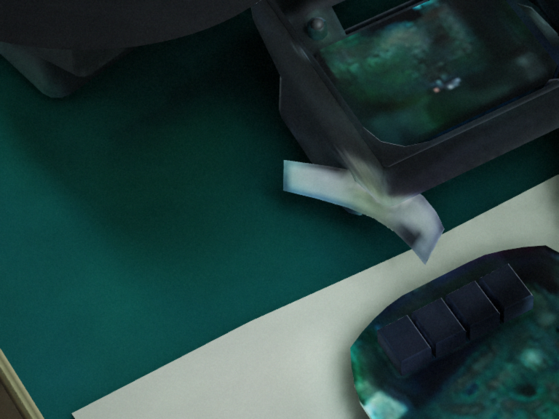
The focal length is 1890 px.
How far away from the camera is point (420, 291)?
568 mm

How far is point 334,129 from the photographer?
1.897 feet

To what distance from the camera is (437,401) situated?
0.55m

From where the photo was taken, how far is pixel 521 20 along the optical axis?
2.019 feet

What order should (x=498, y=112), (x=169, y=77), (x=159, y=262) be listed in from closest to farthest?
(x=498, y=112), (x=159, y=262), (x=169, y=77)

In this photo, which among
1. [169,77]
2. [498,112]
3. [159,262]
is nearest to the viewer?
[498,112]

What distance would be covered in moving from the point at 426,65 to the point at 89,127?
11.4 centimetres

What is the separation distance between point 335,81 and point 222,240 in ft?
0.20

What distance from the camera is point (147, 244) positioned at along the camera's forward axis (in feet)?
1.97

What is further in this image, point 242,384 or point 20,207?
point 20,207

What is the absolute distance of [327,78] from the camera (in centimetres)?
56.7

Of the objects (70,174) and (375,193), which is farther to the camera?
(70,174)

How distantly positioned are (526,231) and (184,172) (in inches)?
4.42

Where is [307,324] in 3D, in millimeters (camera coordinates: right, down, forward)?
(9, 35, 577)

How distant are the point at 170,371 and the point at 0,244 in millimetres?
75

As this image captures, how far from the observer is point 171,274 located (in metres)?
0.59

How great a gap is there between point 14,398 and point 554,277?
172mm

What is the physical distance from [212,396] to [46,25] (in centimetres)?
26.3

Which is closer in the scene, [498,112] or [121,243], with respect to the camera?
[498,112]

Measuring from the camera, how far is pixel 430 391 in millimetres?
547

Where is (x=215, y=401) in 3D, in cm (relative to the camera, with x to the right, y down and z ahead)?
(-1.9, 5.7, 56.4)

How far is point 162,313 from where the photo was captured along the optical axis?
0.58 m

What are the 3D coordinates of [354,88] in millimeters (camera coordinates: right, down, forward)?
(24, -39, 601)
